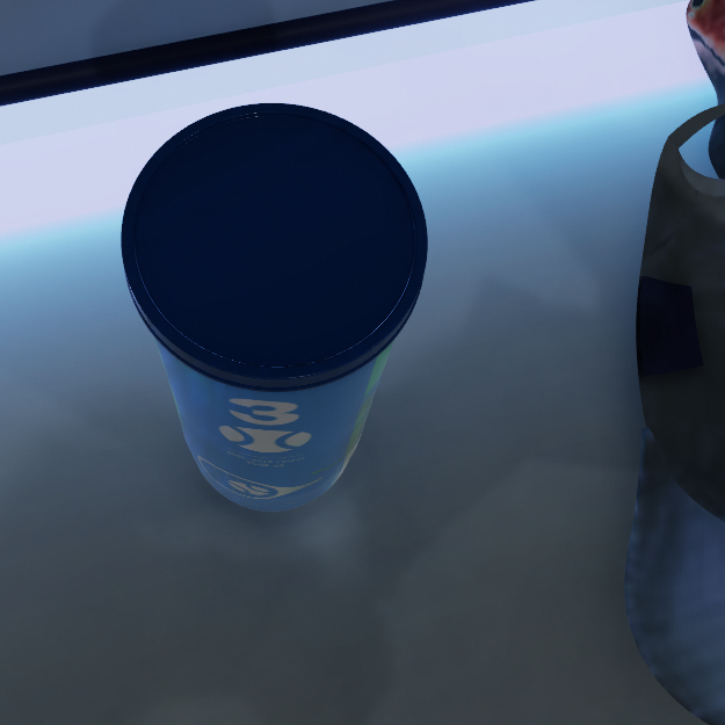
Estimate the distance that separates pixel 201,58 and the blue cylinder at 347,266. Roughly 249 mm in a straight line.
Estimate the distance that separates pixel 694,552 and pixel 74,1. Roughly 338 mm in a straight line.
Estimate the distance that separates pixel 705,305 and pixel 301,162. Roughly 289 mm in a straight line.
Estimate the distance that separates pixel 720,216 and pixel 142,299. Roughly 326 mm in a straight line.
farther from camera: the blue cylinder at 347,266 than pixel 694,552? no
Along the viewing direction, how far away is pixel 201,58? Around 463 mm.
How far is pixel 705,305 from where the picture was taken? The depth is 484 mm.
